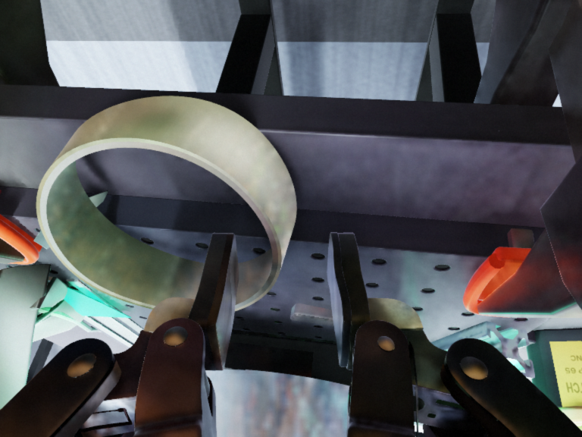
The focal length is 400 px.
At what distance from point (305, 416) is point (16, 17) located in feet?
0.77

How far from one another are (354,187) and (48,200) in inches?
4.13

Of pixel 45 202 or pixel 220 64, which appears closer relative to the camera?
pixel 45 202

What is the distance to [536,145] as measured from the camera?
0.402 feet

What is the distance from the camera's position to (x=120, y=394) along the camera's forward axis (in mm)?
86

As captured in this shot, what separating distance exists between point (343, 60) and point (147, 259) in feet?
3.39

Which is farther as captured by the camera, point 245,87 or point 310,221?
point 245,87

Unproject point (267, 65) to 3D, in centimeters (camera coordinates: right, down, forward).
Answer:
(-5.2, -33.4, 88.4)

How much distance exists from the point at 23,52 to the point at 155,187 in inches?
3.41

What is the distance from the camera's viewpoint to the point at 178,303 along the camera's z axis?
0.11 metres

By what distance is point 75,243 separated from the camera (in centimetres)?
15.1

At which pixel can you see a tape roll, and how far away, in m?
[73,229], 0.151 m

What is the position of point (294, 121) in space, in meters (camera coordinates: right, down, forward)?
(0.001, -0.032, 0.134)

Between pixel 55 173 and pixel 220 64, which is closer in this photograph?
pixel 55 173

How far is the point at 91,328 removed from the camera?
13.22 inches

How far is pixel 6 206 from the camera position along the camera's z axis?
0.18 m

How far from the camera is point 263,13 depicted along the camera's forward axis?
2.926ft

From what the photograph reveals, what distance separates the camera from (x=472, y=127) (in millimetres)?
128
